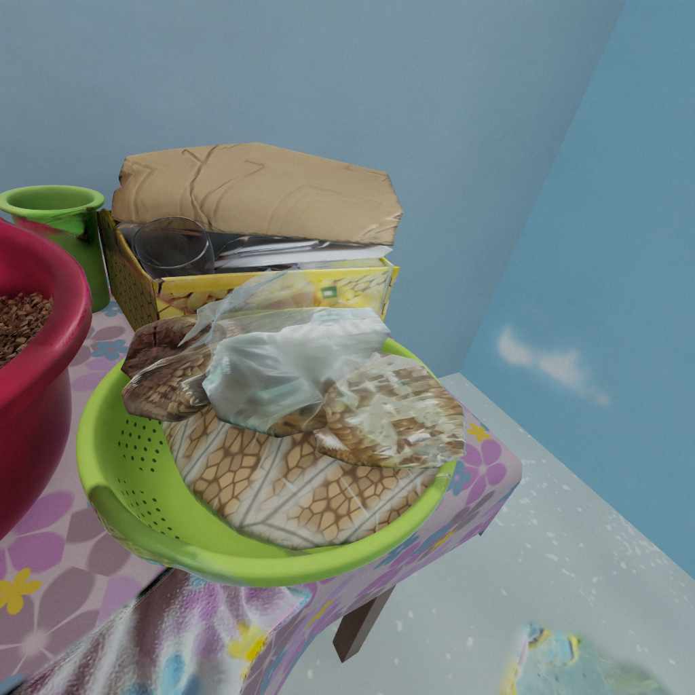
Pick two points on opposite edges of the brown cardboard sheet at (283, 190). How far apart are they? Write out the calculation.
Real size ~ 39.0 cm
Opposite edges: (118, 178), (398, 199)
Size in pixels = sqrt((398 - 118)**2 + (199 - 178)**2) = 281 px
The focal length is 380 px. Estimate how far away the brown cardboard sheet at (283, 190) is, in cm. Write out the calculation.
Depth = focal length * real size / size in pixels = 380 * 39.0 / 281 = 52.7 cm
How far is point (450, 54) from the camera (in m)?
1.054
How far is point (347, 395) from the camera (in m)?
0.297
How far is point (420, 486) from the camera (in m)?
0.319
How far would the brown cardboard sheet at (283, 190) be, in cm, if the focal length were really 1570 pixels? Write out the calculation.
Depth = focal length * real size / size in pixels = 1570 * 39.0 / 281 = 217.9 cm
